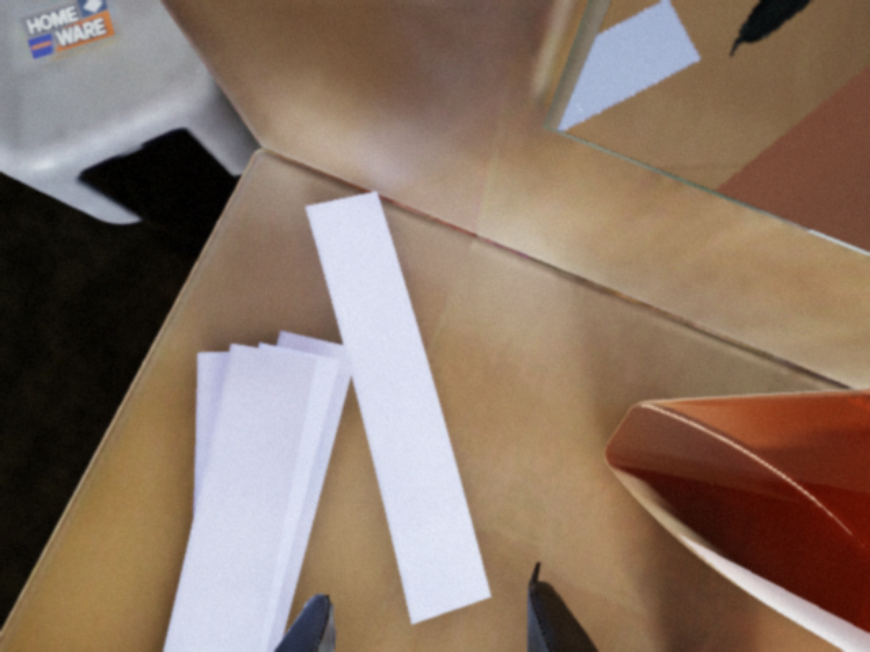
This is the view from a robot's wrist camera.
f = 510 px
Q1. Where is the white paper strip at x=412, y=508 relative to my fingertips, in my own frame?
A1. left by 0.2 in, up by 0.1 in, forward by 0.9 in

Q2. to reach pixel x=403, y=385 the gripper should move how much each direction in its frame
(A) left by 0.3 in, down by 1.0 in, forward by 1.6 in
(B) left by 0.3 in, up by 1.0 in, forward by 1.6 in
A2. B

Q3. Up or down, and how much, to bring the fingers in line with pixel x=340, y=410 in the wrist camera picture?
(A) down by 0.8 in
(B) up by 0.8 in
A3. B

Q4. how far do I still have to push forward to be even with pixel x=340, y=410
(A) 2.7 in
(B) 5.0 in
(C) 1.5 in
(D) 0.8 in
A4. C

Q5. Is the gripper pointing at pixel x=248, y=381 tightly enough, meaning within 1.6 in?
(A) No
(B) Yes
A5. A

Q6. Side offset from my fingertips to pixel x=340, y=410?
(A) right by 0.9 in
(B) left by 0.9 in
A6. B

